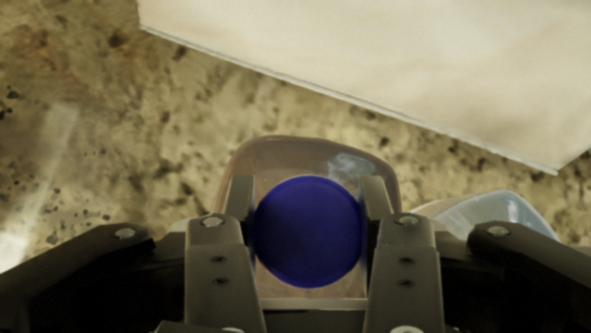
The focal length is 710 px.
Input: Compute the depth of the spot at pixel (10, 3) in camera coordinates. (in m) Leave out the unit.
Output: 0.412
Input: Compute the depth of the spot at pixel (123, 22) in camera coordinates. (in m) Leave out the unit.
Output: 0.412
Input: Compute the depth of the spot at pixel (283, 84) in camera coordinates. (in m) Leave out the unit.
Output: 0.410
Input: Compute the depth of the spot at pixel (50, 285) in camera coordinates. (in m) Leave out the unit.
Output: 0.126
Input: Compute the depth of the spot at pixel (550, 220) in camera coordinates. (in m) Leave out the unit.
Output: 0.405
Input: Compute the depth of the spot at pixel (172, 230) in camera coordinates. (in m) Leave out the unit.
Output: 0.163
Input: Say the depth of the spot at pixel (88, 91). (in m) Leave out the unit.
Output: 0.408
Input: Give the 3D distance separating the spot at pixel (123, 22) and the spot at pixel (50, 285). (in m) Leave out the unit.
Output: 0.309
